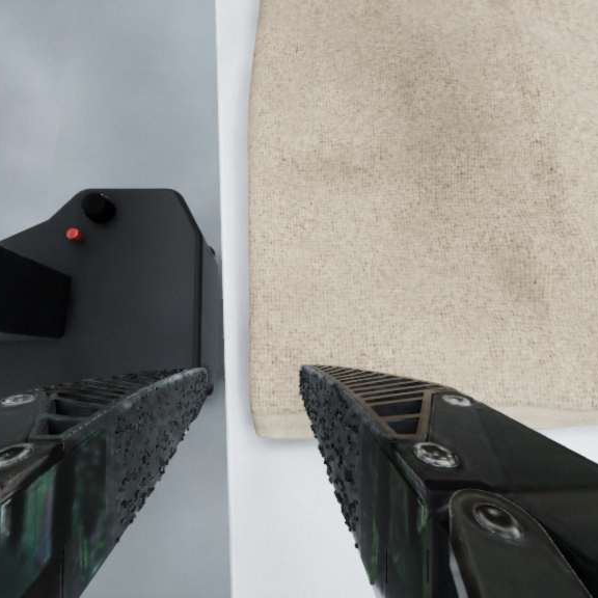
Prompt: Is moving up or moving down in the wrist cam view what aims the gripper at the point at column 228, row 233?
Response: up

Prompt: how much do we translate the arm in the plane normal to the approach direction to target the point at column 594, row 37
Use mm.
Response: 219 right, 202 up

Prompt: How far should you strafe to line up with the point at column 328, row 1, in mm?
Response: 49 right

Prompt: Does the point at column 228, row 233 lie on the left-hand or right-hand side of the gripper?
Response: left

Prompt: Please tell me if, in the camera image, the end effector must shift up or down to be aimed at the point at column 328, row 1.
Response: up

Prompt: How far to go forward till I'm level with the point at column 228, row 233, in mm? Digits only.
Response: 61

